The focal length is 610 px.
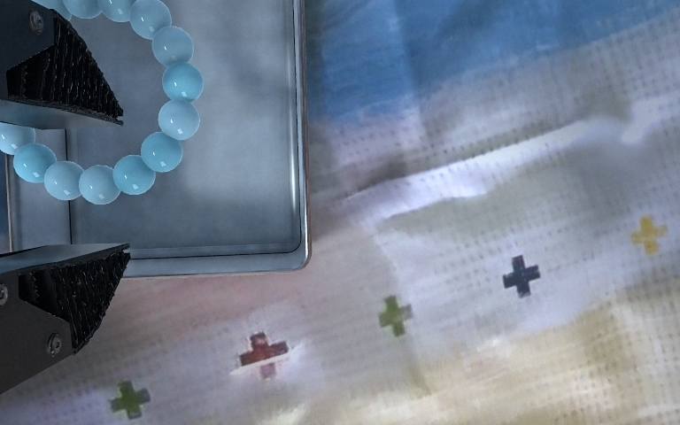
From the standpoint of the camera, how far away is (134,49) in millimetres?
272

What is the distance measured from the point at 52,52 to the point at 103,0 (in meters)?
0.043

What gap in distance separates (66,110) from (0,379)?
0.066 metres

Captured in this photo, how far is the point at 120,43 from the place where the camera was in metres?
0.272

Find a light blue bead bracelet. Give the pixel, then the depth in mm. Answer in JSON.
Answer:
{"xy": [93, 187], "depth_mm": 184}

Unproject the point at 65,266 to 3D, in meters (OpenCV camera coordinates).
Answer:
(-0.066, 0.013, 0.147)

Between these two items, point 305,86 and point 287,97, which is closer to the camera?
point 305,86

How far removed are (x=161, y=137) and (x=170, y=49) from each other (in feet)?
0.086

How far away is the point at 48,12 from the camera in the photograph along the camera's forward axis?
14.5 centimetres

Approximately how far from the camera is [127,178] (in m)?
0.183

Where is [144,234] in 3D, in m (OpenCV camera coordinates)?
(-0.088, 0.010, 0.276)

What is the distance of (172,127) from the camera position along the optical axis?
0.182 meters

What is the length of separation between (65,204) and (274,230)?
0.092 metres

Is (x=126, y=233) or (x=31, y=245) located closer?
(x=31, y=245)

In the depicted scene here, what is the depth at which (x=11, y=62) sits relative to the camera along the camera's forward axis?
0.130 meters

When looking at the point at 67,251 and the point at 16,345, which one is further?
the point at 67,251

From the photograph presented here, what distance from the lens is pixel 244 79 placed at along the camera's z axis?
0.912 feet

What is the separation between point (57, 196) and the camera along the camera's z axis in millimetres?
187
